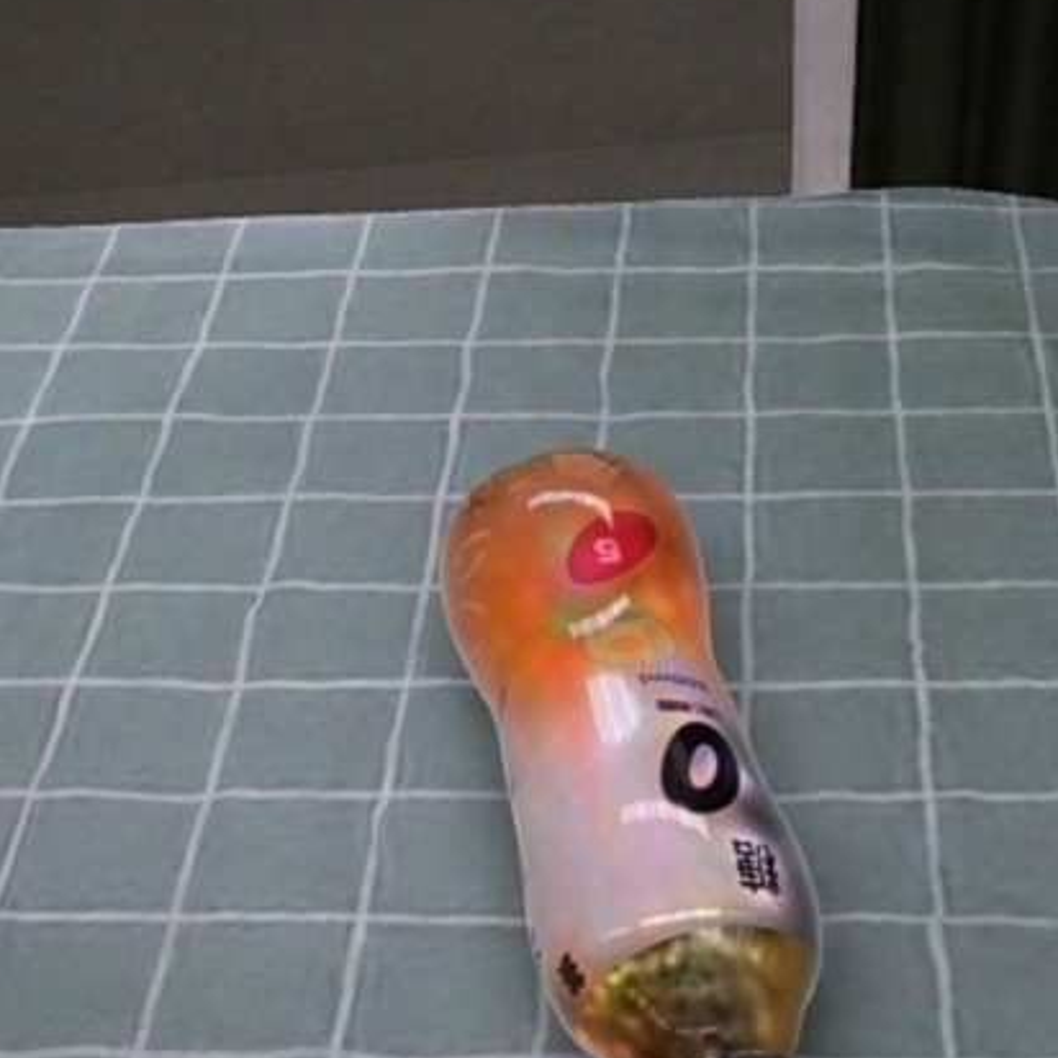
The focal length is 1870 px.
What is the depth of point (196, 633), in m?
0.546
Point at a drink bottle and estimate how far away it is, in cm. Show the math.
Pixel: (579, 597)
Edge pixels: (511, 803), (749, 741)
Span in the image = √((749 - 511)² + (803 - 741)²) = 246 px
True span ≈ 5.8 cm
Distance from the camera = focal length · true span / span in the image = 1870 · 5.8 / 246 = 44.1 cm
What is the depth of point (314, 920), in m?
0.469
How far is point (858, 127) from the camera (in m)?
1.029
